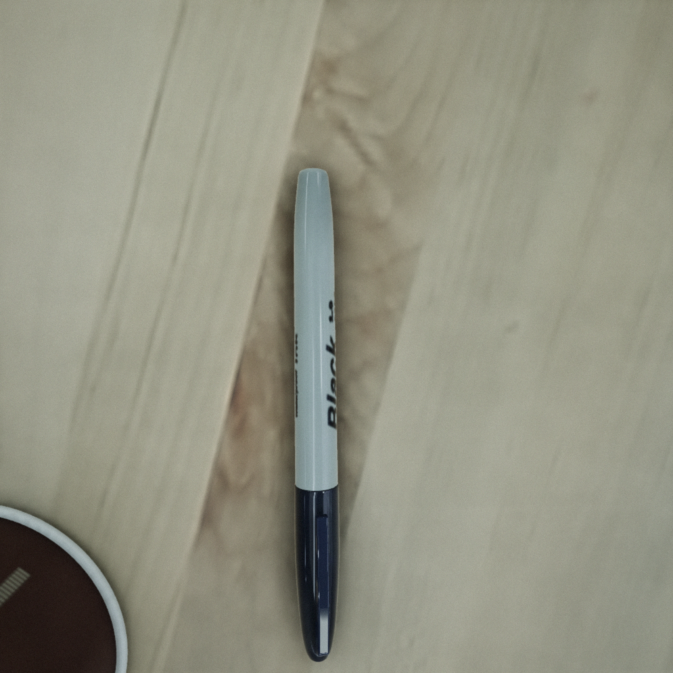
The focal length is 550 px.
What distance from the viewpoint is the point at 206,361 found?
6.15 inches

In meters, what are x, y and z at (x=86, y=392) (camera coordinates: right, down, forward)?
(-0.072, 0.016, 0.157)

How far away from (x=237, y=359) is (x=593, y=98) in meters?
0.122

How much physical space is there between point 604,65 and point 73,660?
212mm

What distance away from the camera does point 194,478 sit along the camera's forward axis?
0.159m

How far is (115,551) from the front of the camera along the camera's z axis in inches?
6.34

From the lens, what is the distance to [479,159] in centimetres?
15.2

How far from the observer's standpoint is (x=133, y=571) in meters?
0.161

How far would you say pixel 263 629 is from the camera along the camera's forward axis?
16.3cm

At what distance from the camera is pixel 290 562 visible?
0.530 feet

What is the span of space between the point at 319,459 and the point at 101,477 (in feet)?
0.215

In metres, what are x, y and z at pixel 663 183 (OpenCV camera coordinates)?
(0.091, -0.043, 0.153)

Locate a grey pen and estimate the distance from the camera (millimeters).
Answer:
[313, 303], 144 millimeters

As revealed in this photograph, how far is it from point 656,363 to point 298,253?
0.350 ft

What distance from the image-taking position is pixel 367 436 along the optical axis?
158 mm
